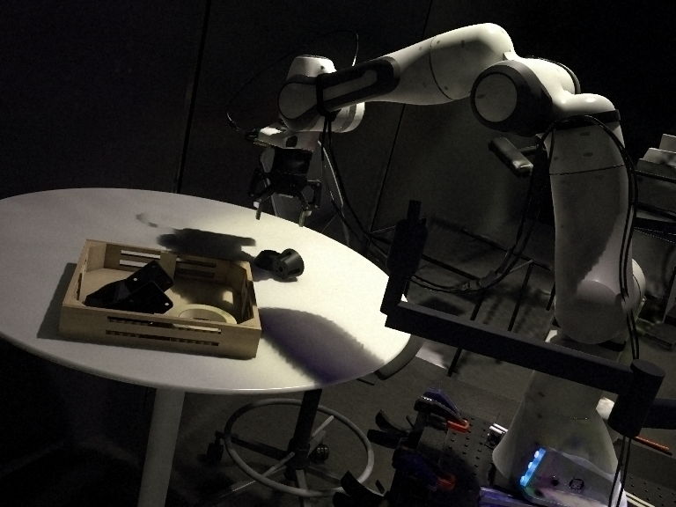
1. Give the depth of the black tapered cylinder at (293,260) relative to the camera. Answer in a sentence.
I'd estimate 1.45 m.
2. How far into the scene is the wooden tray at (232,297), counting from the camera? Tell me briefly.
About 1.33 m from the camera.
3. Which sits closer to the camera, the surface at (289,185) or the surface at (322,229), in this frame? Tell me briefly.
the surface at (289,185)
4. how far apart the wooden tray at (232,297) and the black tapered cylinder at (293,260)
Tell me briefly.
Around 0.18 m, point to point.
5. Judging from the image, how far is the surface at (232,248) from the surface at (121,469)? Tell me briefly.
Best guess: 1.23 m.
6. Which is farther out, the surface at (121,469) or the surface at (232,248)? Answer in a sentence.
The more distant is the surface at (121,469).
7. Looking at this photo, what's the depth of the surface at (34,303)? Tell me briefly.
About 1.14 m from the camera.
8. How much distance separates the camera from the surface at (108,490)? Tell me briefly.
Estimated at 2.30 m.
